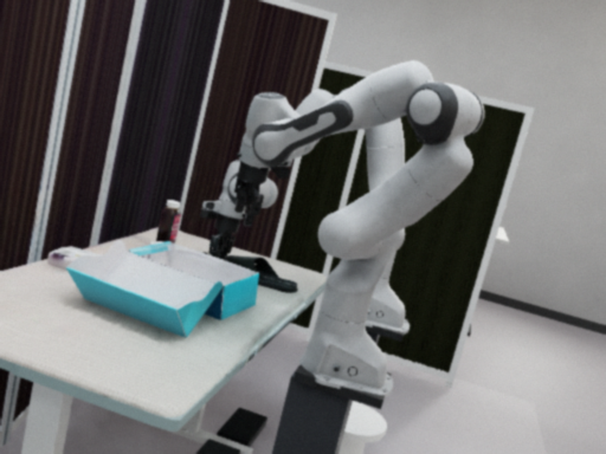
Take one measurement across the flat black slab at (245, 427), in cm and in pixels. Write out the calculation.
Real span ≈ 14.1 cm
Opposite edges: (227, 420), (260, 433)
Apparent span = √((260 - 227)² + (433 - 420)²) = 35 px
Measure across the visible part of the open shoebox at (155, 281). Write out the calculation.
Real span ≈ 43.6 cm
Opposite edges: (84, 255), (240, 312)
Apparent span = √((240 - 84)² + (312 - 255)²) = 166 px
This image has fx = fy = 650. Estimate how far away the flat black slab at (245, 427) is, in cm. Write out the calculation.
Distance = focal length × real span / apparent span = 650 × 14.1 / 35 = 261.9 cm
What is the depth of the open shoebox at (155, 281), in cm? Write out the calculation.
Distance = focal length × real span / apparent span = 650 × 43.6 / 166 = 170.7 cm
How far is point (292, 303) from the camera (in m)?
2.014
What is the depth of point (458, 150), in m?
1.296
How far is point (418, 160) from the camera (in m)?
1.330
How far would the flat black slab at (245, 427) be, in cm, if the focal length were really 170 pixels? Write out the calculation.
Distance = focal length × real span / apparent span = 170 × 14.1 / 35 = 68.5 cm
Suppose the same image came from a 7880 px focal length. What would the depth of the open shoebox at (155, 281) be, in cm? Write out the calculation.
Distance = focal length × real span / apparent span = 7880 × 43.6 / 166 = 2069.7 cm
